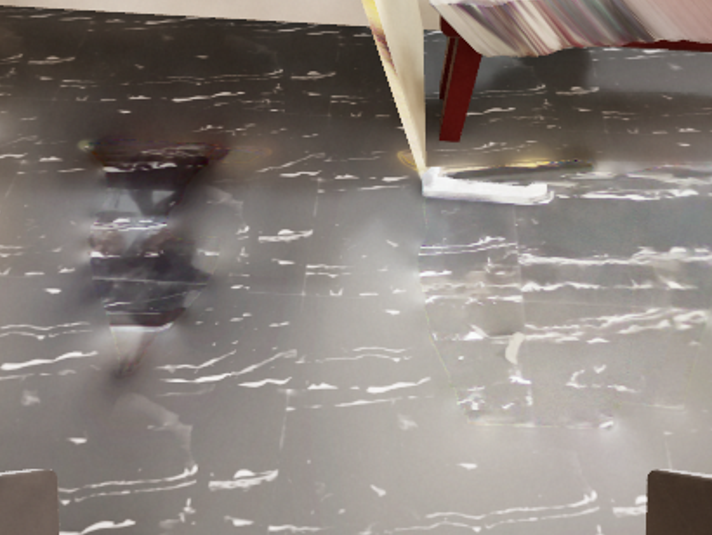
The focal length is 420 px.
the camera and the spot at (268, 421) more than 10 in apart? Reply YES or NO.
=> YES
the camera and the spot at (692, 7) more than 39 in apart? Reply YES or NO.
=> NO
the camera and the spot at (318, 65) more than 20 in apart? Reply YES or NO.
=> YES
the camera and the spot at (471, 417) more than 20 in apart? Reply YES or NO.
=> YES
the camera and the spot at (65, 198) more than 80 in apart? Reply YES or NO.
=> NO
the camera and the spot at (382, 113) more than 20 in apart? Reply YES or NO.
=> YES
